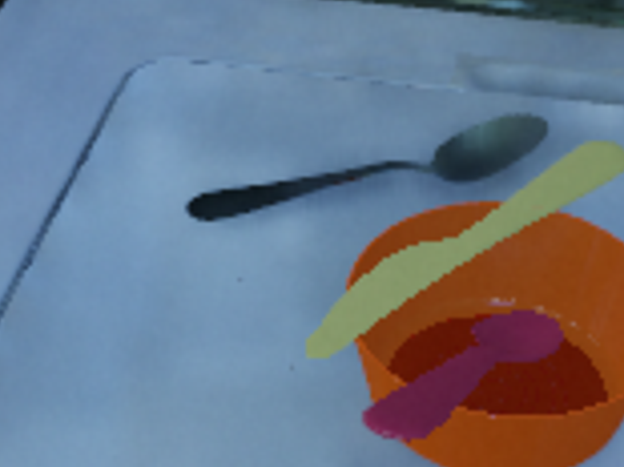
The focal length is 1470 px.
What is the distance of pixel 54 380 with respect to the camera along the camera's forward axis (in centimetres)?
57.0

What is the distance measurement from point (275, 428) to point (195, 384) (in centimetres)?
3.9

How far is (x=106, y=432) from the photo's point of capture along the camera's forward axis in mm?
550

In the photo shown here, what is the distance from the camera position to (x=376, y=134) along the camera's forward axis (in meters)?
0.702

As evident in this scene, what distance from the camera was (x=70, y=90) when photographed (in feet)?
2.382

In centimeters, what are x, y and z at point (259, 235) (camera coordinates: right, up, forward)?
(-2.3, -0.1, 64.3)

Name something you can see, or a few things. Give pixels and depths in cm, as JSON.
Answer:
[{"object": "yellow knife", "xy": [489, 231], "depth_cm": 56.1}, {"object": "silver spoon", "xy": [497, 142], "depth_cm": 68.1}, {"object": "pink spoon", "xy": [497, 332], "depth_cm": 58.1}]

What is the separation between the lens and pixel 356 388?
1.876 ft

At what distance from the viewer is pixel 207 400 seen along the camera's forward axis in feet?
1.852

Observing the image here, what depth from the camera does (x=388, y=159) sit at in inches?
27.06

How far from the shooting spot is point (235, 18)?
78.1cm

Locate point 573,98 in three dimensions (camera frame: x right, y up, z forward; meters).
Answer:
(0.131, 0.067, 0.744)
